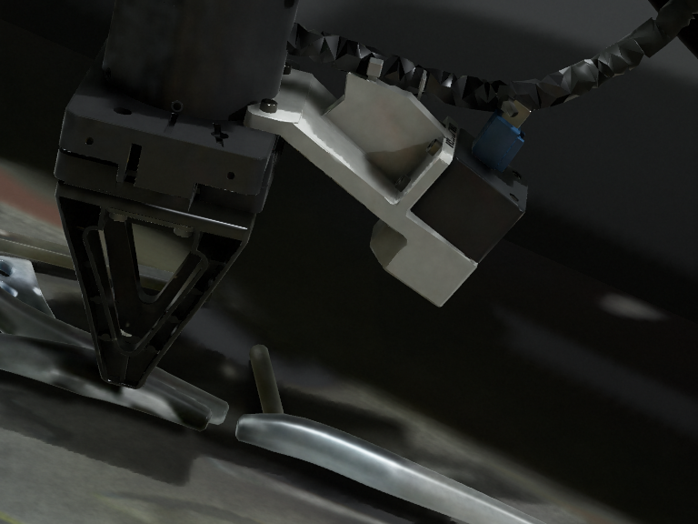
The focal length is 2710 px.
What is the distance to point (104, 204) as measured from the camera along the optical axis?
2.791 ft

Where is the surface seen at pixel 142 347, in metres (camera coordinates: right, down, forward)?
(-0.067, 0.028, 0.884)

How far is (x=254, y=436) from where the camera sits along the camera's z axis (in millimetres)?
905

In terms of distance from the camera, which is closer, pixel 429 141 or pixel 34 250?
pixel 429 141

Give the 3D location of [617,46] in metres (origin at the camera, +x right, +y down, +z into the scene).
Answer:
(0.086, -0.069, 0.874)

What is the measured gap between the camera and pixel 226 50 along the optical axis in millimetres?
842

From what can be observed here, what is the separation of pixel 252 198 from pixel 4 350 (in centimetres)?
10.1

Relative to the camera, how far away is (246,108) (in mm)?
856

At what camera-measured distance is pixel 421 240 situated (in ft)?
2.85

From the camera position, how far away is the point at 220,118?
85.2 centimetres

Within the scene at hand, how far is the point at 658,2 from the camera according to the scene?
3.311ft

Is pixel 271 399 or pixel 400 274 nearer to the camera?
pixel 400 274

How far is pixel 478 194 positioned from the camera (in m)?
0.86

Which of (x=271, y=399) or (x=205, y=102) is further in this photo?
(x=271, y=399)

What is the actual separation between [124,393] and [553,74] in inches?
6.97

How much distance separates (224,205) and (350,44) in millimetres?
66

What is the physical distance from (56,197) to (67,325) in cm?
7.3
